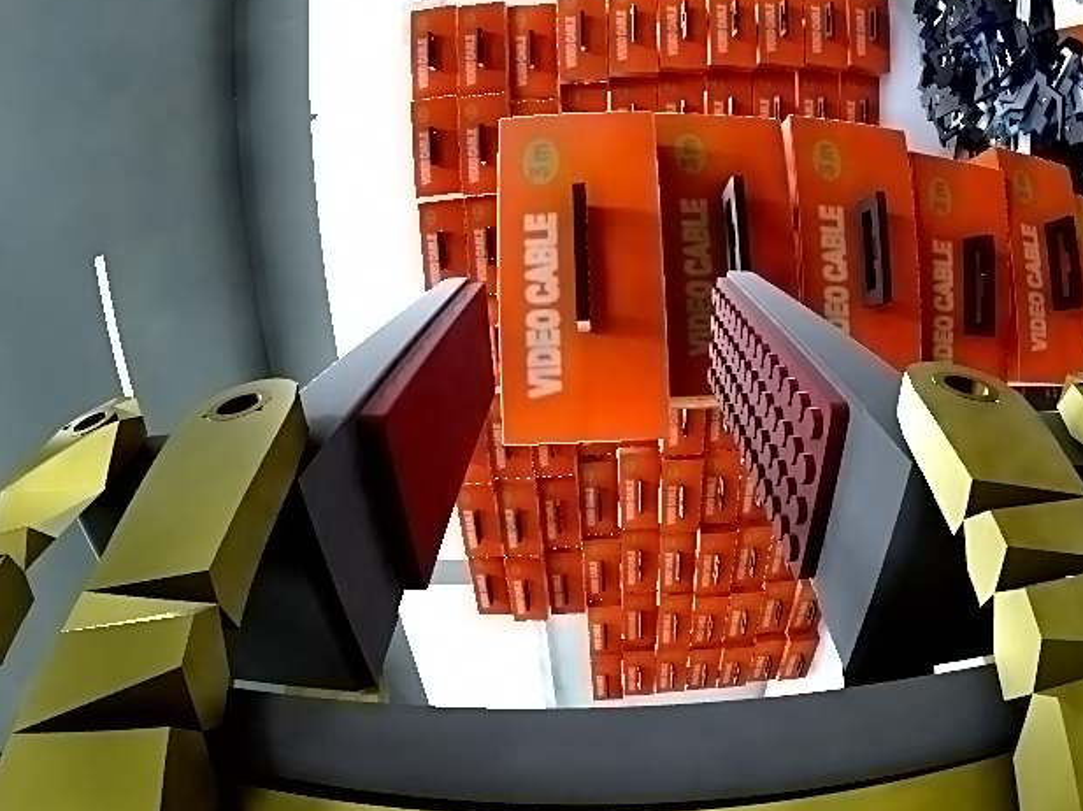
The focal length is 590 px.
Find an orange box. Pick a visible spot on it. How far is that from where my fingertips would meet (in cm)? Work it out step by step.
Where the fingertips would meet: pixel (600, 335), depth ≈ 10.3 cm
Orange box: pixel (602, 190), depth ≈ 15.1 cm
Forward = object depth − fingertip depth = 15.1 − 10.3 = 4.8 cm
Right of the fingertips ≈ -0.1 cm
Down from the fingertips ≈ -5.6 cm
Straight-line distance = √(forward² + right² + down²) = √(4.8² + (-0.1)² + (-5.6)²) = 7.4 cm
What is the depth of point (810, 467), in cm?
5.6
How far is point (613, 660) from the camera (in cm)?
80.4
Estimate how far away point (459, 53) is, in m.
0.434
